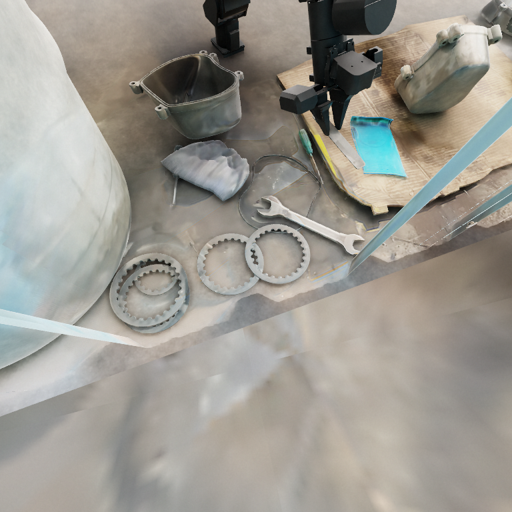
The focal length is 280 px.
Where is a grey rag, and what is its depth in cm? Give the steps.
Location: (215, 166)
Opposite edges: (182, 147), (241, 185)
Size in pixels = sqrt((241 - 182)**2 + (185 - 147)**2) = 70 px
Physical size ~ 14.1 cm
Depth = focal length * physical size / size in pixels = 280 * 14.1 / 70 = 56.4 cm
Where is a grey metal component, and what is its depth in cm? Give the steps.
Location: (421, 88)
Opposite edges: (432, 45), (473, 87)
Size in pixels = sqrt((473 - 432)**2 + (87 - 45)**2) = 59 px
Physical size ~ 12.2 cm
Depth = focal length * physical size / size in pixels = 280 * 12.2 / 59 = 57.9 cm
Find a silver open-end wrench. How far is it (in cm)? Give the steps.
Location: (344, 243)
Opposite edges: (270, 207), (352, 244)
Size in pixels = sqrt((352 - 270)**2 + (244 - 207)**2) = 90 px
Physical size ~ 17.0 cm
Depth = focal length * physical size / size in pixels = 280 * 17.0 / 90 = 52.9 cm
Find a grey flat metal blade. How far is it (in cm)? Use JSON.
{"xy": [349, 151], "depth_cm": 54.6}
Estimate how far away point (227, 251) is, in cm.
51.8
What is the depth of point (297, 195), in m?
0.574
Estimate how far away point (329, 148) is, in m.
0.598
